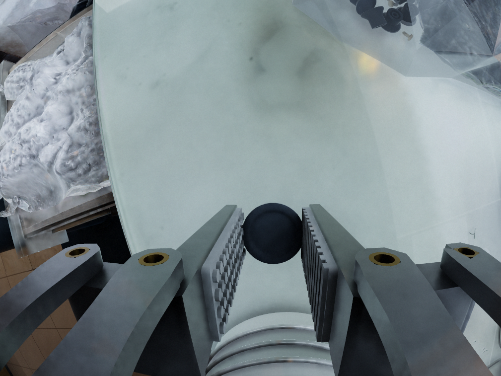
The black knob at pixel (261, 239) measures 2.3 cm across.
The distance between the lens and the black knob at pixel (261, 239) is 10.3 cm.
